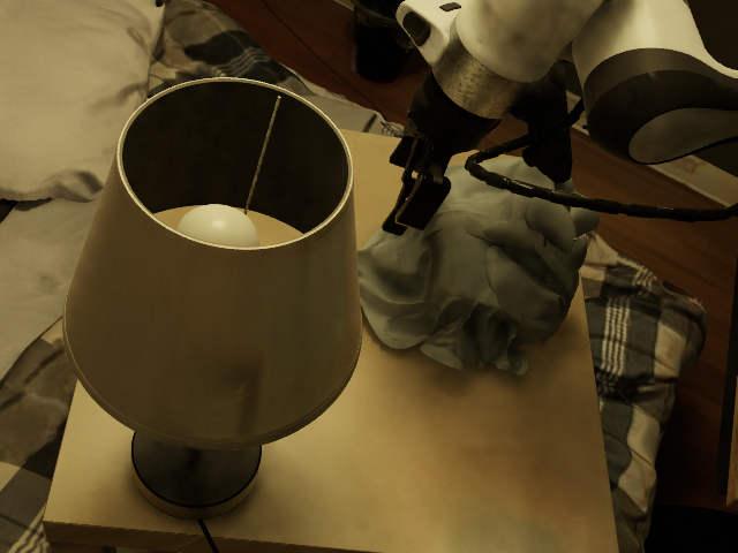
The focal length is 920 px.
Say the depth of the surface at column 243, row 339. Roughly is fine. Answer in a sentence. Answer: Measured from the camera, the surface at column 243, row 339 is 0.57 m away.
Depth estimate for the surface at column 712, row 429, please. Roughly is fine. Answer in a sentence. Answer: Relative to the camera, the surface at column 712, row 429 sits at a depth of 2.37 m.
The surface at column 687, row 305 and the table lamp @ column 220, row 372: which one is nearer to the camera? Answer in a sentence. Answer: Of the surface at column 687, row 305 and the table lamp @ column 220, row 372, the shallower in depth is the table lamp @ column 220, row 372.
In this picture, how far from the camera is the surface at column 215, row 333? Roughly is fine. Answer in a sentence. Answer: Judging by eye, the surface at column 215, row 333 is 0.56 m from the camera.
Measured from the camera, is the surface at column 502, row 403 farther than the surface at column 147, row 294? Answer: Yes
